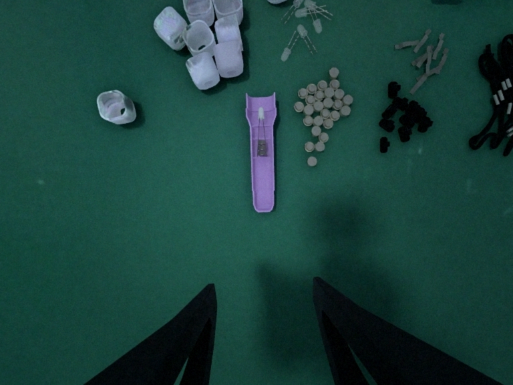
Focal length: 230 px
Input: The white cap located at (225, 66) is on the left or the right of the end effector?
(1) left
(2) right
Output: 1
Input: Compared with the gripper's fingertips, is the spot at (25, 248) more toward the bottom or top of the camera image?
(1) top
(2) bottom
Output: 1
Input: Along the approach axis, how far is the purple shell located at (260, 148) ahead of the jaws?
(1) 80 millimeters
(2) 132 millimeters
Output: 1
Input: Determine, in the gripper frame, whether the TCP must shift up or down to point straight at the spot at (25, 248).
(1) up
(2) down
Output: 2
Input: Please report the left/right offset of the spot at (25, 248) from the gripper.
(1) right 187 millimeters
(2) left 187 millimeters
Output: 2
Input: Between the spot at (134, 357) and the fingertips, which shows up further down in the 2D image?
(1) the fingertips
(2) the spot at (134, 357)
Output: 2
